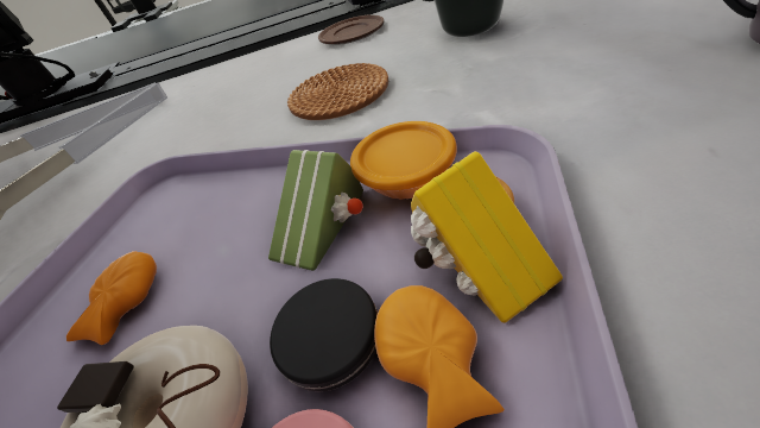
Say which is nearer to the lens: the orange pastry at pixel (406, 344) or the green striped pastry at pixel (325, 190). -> orange pastry
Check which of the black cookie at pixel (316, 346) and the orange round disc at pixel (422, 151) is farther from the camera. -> orange round disc
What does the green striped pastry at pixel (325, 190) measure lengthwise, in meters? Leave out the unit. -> 0.064
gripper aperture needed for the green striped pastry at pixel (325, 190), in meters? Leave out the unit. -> 0.039
